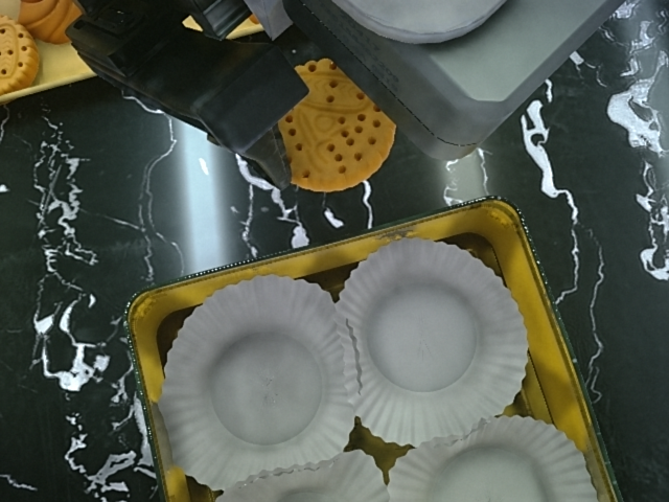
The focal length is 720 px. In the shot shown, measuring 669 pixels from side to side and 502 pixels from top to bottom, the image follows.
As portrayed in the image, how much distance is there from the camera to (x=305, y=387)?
334mm

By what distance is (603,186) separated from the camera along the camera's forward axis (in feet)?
1.187

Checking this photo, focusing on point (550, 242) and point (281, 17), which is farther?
point (550, 242)

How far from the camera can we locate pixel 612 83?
37.6cm

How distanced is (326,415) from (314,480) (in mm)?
29

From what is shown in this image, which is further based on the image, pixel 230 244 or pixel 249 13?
pixel 230 244

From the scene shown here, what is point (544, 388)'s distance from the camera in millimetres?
333

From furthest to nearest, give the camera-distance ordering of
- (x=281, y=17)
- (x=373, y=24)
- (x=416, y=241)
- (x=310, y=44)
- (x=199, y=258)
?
(x=310, y=44) → (x=199, y=258) → (x=416, y=241) → (x=281, y=17) → (x=373, y=24)

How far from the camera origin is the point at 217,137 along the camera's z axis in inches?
5.62

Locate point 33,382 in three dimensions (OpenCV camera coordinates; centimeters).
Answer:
(-14.1, 6.2, 33.8)

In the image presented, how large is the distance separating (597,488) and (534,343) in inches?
2.62

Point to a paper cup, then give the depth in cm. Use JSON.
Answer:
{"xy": [433, 327], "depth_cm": 34.1}

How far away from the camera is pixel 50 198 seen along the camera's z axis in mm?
361

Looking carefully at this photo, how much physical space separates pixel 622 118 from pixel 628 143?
0.046 feet

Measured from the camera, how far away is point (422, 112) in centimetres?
10.5

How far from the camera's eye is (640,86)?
37.6cm

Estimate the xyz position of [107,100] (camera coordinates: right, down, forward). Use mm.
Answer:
(-118, -78, 374)

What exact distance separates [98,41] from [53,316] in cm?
19.6
